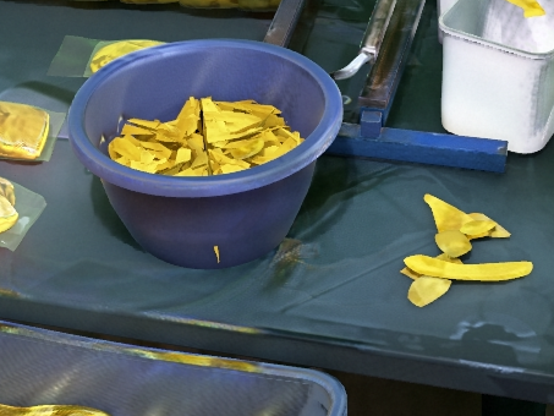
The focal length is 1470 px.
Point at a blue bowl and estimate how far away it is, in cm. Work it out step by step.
Position in the image: (135, 80)
Opposite edges: (84, 83), (305, 195)
Apparent size = sqrt((305 - 84)**2 + (195 - 83)**2) = 248 px
Physical size ~ 25.2 cm
Depth = focal length * physical size / apparent size = 1470 * 25.2 / 248 = 149.4 cm
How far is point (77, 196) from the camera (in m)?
1.554
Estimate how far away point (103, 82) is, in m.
1.493
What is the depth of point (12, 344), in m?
1.448
